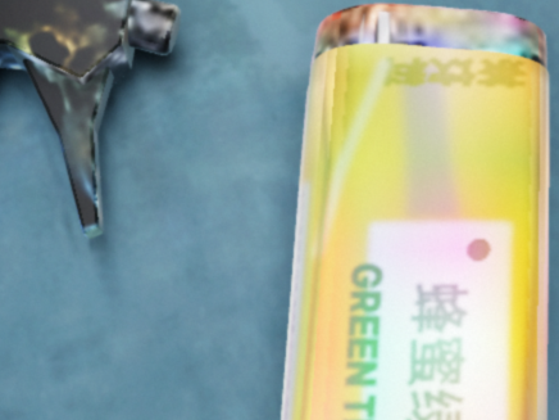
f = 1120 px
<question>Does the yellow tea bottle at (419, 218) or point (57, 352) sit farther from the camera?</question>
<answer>point (57, 352)</answer>
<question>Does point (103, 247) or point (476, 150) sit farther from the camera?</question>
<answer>point (103, 247)</answer>
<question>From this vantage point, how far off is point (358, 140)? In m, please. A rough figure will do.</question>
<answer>approximately 0.27 meters</answer>
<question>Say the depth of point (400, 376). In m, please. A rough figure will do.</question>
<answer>approximately 0.26 meters</answer>
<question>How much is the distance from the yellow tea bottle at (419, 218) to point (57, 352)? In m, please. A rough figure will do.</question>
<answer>approximately 0.12 meters</answer>
